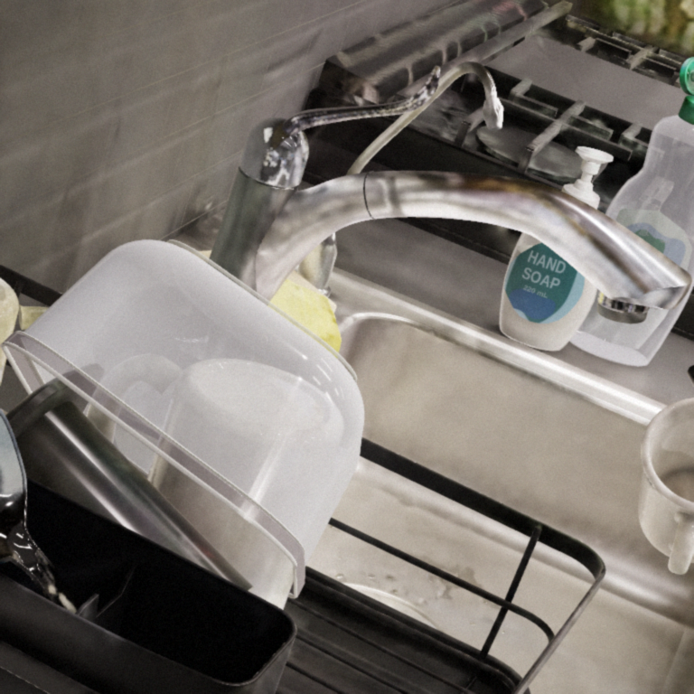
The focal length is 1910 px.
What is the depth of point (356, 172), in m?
1.444
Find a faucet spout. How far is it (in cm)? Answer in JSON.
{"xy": [630, 274], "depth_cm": 116.1}
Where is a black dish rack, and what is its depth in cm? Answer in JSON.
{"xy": [514, 517], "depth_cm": 96.0}
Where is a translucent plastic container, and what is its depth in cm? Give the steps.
Pixel: (194, 338)
Opposite edges: (72, 286), (341, 496)
Size in the image = √((341 − 72)² + (496 − 286)²) = 341 px
True size ≈ 15.6 cm
Distance = focal length × true size / size in the image = 1910 × 15.6 / 341 = 87.4 cm
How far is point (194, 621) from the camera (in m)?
0.753
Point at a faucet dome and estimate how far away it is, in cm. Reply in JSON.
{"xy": [269, 151], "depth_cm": 122.0}
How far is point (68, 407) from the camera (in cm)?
85.9
